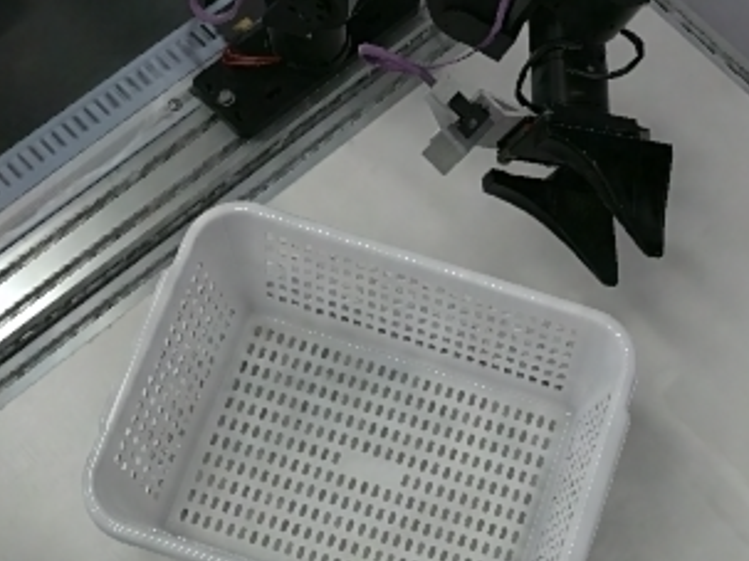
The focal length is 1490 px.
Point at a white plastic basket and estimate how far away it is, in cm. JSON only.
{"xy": [156, 525], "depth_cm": 110.1}
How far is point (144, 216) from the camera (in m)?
1.206
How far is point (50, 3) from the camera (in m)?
1.251
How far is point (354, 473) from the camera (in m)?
1.131
